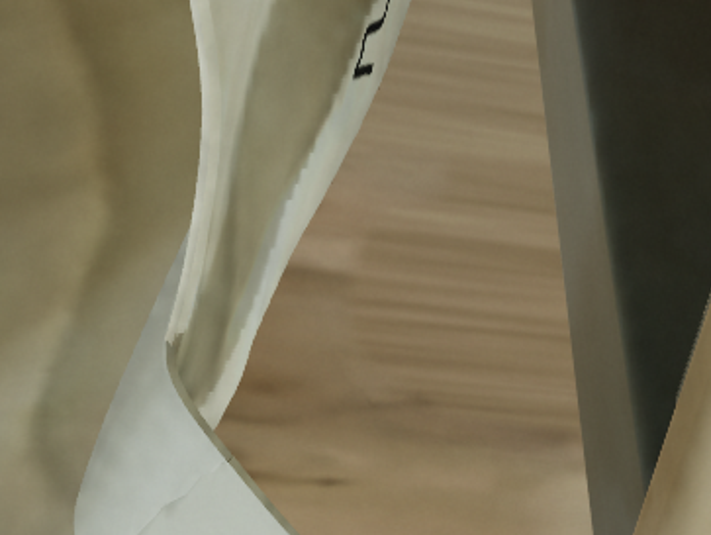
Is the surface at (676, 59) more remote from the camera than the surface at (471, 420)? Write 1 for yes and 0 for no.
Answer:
0
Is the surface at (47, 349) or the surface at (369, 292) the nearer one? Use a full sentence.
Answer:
In the comparison between the surface at (47, 349) and the surface at (369, 292), the closer to the camera is the surface at (47, 349).
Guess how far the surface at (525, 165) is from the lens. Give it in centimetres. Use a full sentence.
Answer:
From where the picture was taken, the surface at (525, 165) is about 119.1 centimetres away.
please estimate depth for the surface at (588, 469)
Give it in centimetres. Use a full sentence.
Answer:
The estimated depth of the surface at (588, 469) from the camera is 45.5 centimetres.
